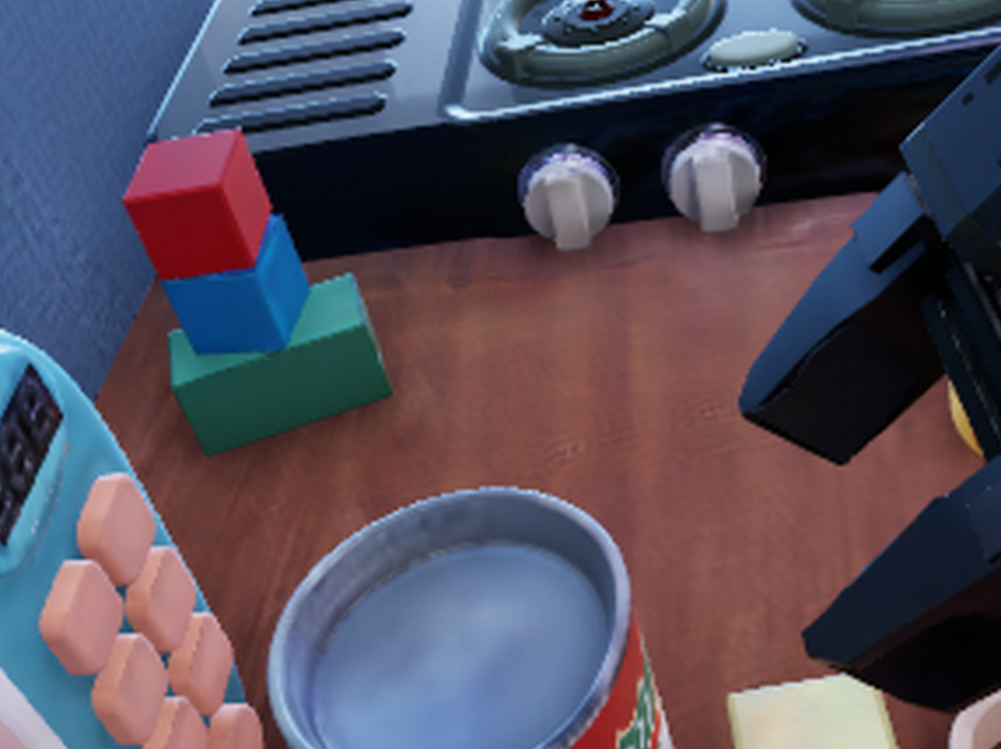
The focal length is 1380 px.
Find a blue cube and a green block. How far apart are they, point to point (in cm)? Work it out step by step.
Blue cube: at (236, 309), depth ≈ 40.1 cm
Green block: at (257, 390), depth ≈ 41.6 cm
Gap in the image plane ≈ 2.4 cm
Depth gap = 41.6 - 40.1 = 1.5 cm
Straight-line distance = √(gap in the image plane² + depth gap²) = √(2.4² + 1.5²) = 2.8 cm
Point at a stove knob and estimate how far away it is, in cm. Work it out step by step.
Position in the image: (712, 183)
Opposite edges: (714, 140), (714, 231)
Size in the image = 231 - 140 = 91 px
True size ≈ 3.0 cm
Distance from the camera = focal length × true size / size in the image = 1380 × 3.0 / 91 = 45.5 cm
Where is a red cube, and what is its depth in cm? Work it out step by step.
Position in the image: (201, 190)
Opposite edges: (185, 136), (209, 272)
Size in the image = √((209 - 185)² + (272 - 136)²) = 138 px
True size ≈ 4.0 cm
Distance from the camera = focal length × true size / size in the image = 1380 × 4.0 / 138 = 40.0 cm
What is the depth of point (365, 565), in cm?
27.4
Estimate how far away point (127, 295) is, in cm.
50.3
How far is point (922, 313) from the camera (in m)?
0.231
